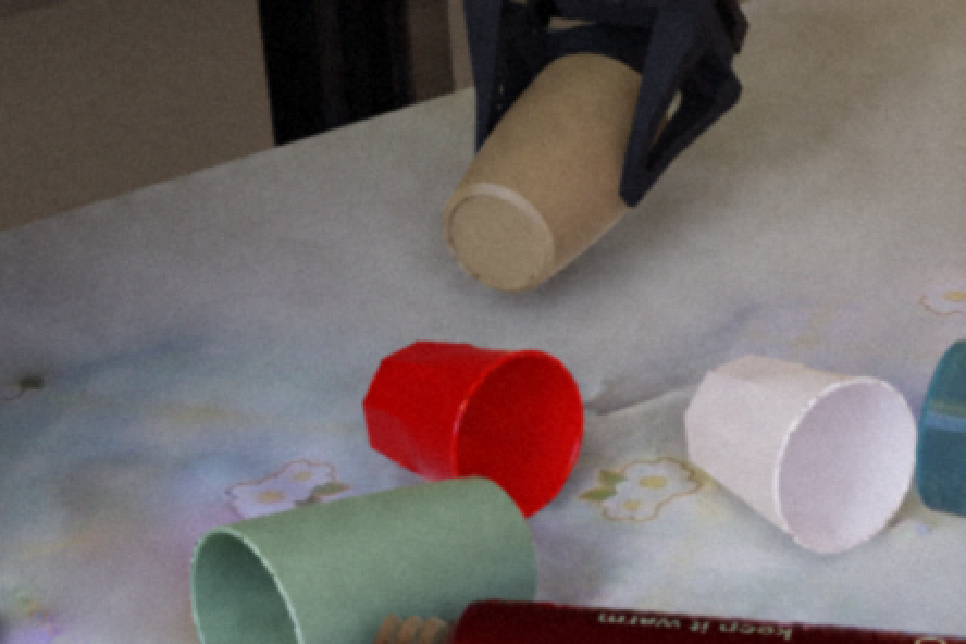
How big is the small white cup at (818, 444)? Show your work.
Actual size ≈ 8.3 cm
Edge pixels: (718, 367), (898, 506)
Apparent size = √((898 − 718)² + (506 − 367)²) = 227 px
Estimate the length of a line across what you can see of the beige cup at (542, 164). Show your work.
Actual size ≈ 6.5 cm
Edge pixels: (496, 126), (613, 223)
Apparent size = √((613 − 496)² + (223 − 126)²) = 152 px
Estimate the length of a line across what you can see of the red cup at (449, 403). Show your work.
Actual size ≈ 8.2 cm
Edge pixels: (374, 376), (578, 450)
Apparent size = √((578 − 374)² + (450 − 376)²) = 217 px
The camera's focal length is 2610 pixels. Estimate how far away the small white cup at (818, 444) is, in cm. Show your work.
Distance from the camera = focal length × actual size / apparent size = 2610 × 8.3 / 227 = 95.4 cm
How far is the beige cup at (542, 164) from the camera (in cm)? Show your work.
Distance from the camera = focal length × actual size / apparent size = 2610 × 6.5 / 152 = 111.6 cm
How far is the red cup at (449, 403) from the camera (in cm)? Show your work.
Distance from the camera = focal length × actual size / apparent size = 2610 × 8.2 / 217 = 98.6 cm
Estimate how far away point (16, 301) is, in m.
1.165
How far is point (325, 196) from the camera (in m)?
1.230
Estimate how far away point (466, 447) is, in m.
1.013
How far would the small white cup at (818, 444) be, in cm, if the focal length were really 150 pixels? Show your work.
Distance from the camera = focal length × actual size / apparent size = 150 × 8.3 / 227 = 5.5 cm
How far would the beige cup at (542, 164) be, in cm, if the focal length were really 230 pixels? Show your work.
Distance from the camera = focal length × actual size / apparent size = 230 × 6.5 / 152 = 9.8 cm
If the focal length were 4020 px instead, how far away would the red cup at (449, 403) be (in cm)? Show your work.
Distance from the camera = focal length × actual size / apparent size = 4020 × 8.2 / 217 = 151.9 cm
